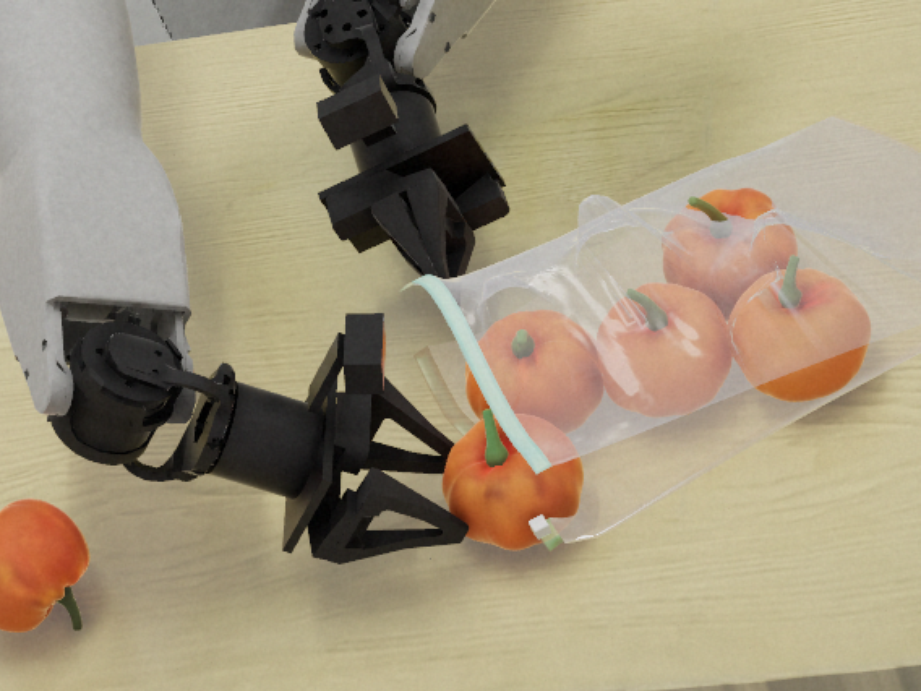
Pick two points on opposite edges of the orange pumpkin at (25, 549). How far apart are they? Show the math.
Physical span ≈ 8.1 cm
Edges: (16, 632), (31, 498)
Span in the image = √((31 − 16)² + (632 − 498)²) = 135 px
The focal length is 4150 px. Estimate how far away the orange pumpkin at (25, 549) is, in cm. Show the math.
Distance = focal length × physical span / span in the image = 4150 × 8.1 / 135 = 249.0 cm
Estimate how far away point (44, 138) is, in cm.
245.4
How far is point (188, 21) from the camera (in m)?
3.451
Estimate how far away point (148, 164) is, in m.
2.469
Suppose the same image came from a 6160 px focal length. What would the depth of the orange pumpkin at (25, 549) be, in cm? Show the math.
Distance = focal length × physical span / span in the image = 6160 × 8.1 / 135 = 369.6 cm
